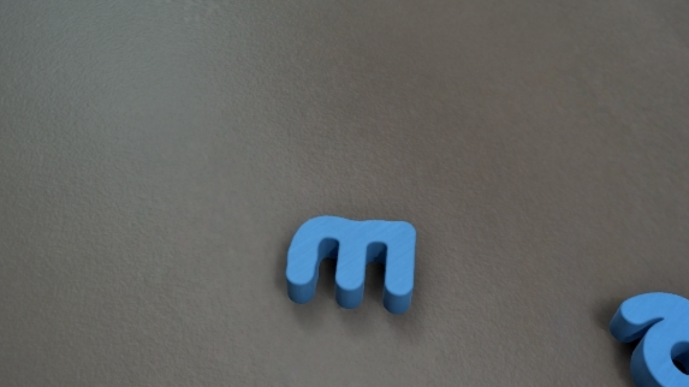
what is the distance from camera to the spot at (30, 52) minus the distance to the spot at (235, 301)
1. 13.7 centimetres 2. 1.3 centimetres 3. 2.8 centimetres 4. 6.3 centimetres
4. 6.3 centimetres
What is the depth separation between the spot at (469, 295) and the spot at (528, 33), the farther of the two?
1. 7.0 centimetres 2. 14.8 centimetres 3. 31.1 centimetres
1. 7.0 centimetres
Distance of the spot at (195, 383) from the lens?
1. 19.3 centimetres 2. 35.3 centimetres 3. 64.4 centimetres 4. 117.6 centimetres
1. 19.3 centimetres
distance camera the spot at (629, 334)
1. 9.5 centimetres 2. 4.5 centimetres 3. 19.9 centimetres 4. 41.7 centimetres
3. 19.9 centimetres
